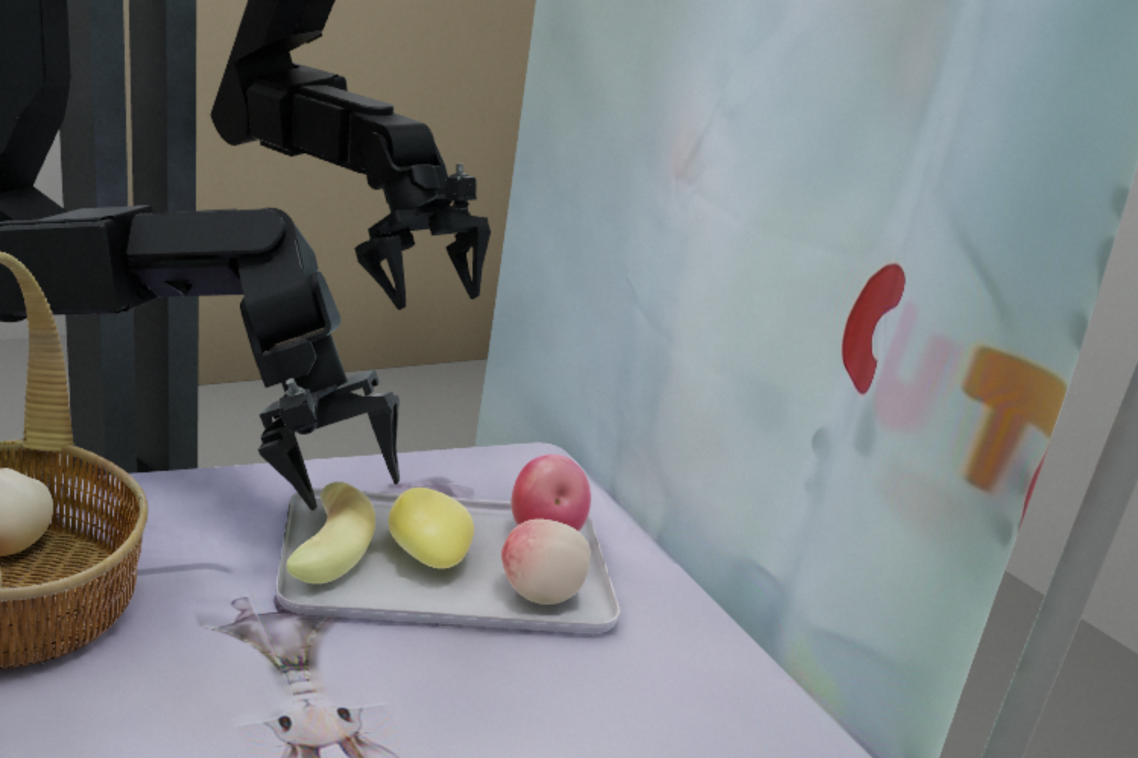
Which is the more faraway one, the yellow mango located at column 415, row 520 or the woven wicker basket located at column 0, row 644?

yellow mango

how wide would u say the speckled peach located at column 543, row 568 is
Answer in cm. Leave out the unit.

7.6

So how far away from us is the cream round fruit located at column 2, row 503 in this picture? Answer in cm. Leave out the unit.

101.8

